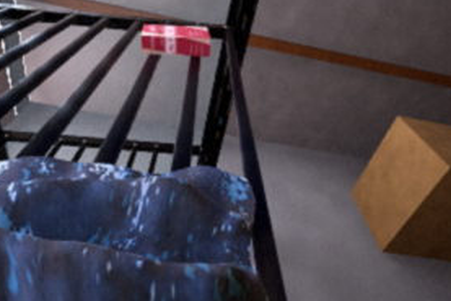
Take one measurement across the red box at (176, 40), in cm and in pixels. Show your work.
True size ≈ 8.1 cm
Endpoints: (141, 39), (209, 41)
Size in the image = √((209 − 141)² + (41 − 39)²) = 68 px
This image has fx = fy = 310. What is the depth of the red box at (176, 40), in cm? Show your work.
Distance from the camera = focal length × true size ÷ size in the image = 310 × 8.1 ÷ 68 = 36.9 cm
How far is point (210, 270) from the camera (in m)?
0.105
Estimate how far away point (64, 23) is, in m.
0.462
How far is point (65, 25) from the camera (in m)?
0.466
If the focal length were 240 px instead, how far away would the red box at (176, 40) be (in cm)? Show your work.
Distance from the camera = focal length × true size ÷ size in the image = 240 × 8.1 ÷ 68 = 28.6 cm
